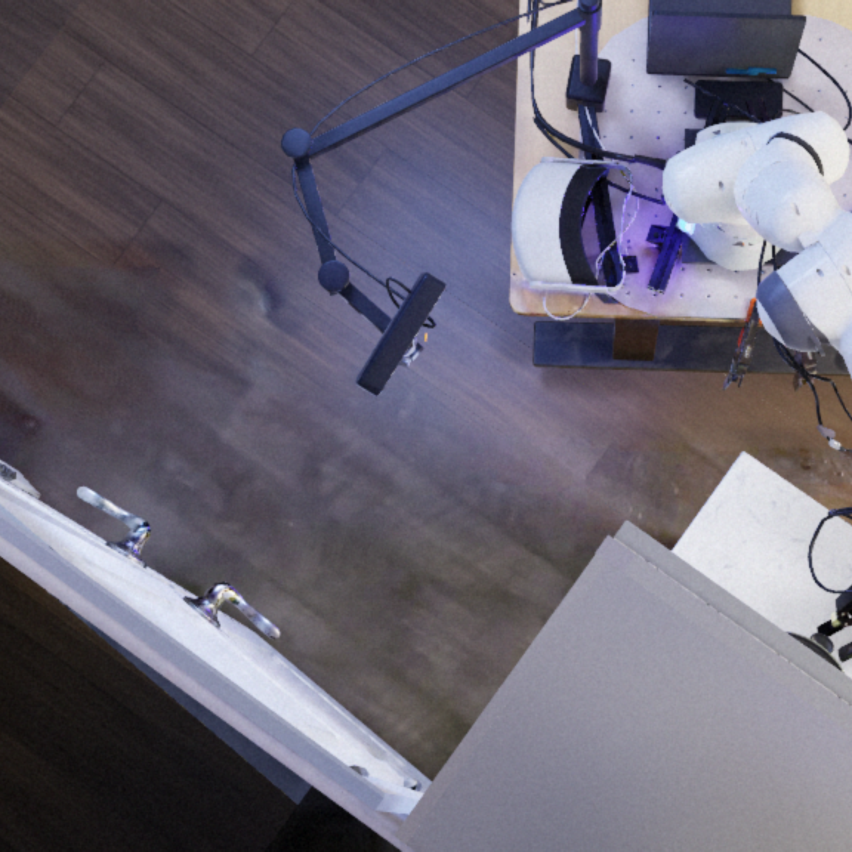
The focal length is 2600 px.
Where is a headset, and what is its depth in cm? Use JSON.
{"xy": [550, 252], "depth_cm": 379.3}
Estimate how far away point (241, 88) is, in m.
4.724
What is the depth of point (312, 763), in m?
2.427
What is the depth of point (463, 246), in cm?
466.2
